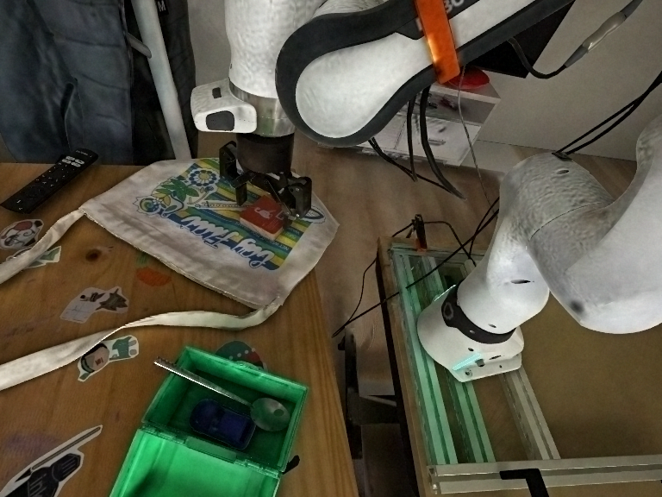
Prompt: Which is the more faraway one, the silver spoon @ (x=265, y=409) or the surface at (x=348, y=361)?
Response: The surface at (x=348, y=361)

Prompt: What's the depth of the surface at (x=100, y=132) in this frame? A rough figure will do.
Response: Around 0.63 metres

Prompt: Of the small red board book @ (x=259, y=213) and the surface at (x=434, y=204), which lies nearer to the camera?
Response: The small red board book @ (x=259, y=213)

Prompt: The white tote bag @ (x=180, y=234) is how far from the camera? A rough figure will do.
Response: Around 0.48 metres

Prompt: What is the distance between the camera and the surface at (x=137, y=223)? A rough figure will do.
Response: Around 0.48 metres

